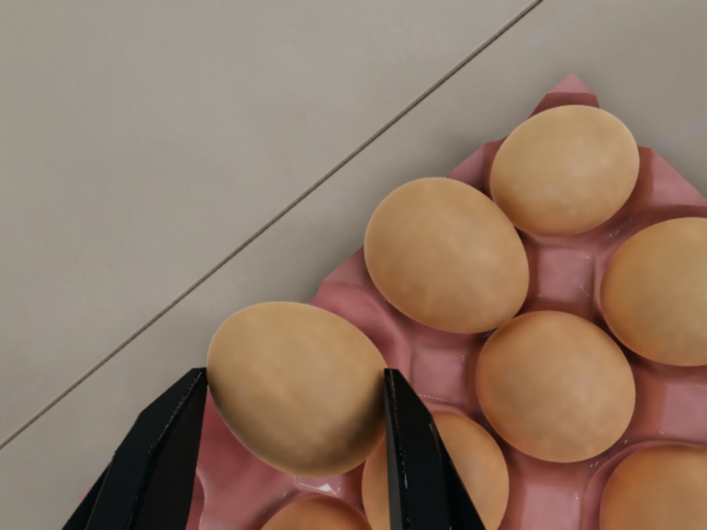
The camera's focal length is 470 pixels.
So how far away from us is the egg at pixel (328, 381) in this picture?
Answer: 0.110 meters
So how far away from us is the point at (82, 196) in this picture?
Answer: 0.240 meters
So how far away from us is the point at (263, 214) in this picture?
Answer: 0.213 meters
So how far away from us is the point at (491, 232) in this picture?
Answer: 0.125 meters
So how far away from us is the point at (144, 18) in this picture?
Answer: 0.241 meters
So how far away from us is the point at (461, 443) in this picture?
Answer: 0.125 meters
